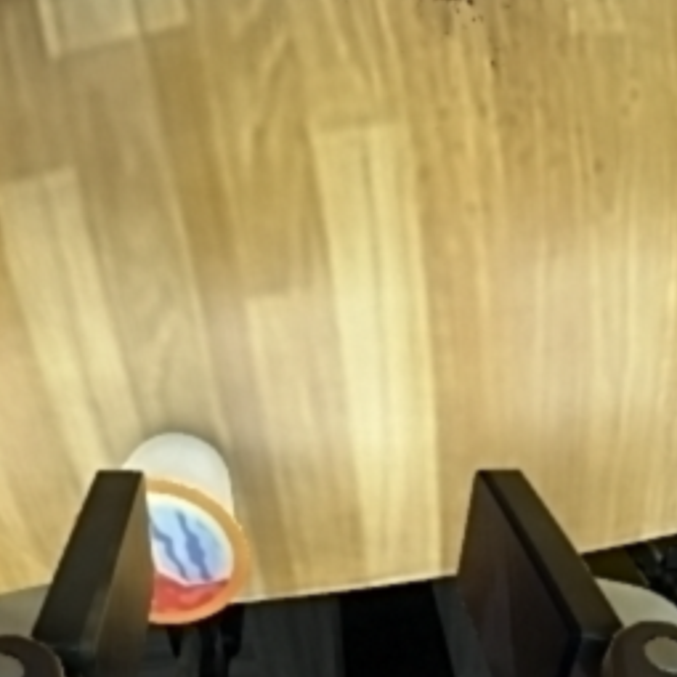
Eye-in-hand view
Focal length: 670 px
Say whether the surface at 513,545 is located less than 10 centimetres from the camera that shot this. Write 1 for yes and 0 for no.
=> 1
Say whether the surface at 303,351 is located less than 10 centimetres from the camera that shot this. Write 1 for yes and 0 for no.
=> 0
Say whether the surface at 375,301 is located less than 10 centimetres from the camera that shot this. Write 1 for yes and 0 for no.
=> 0
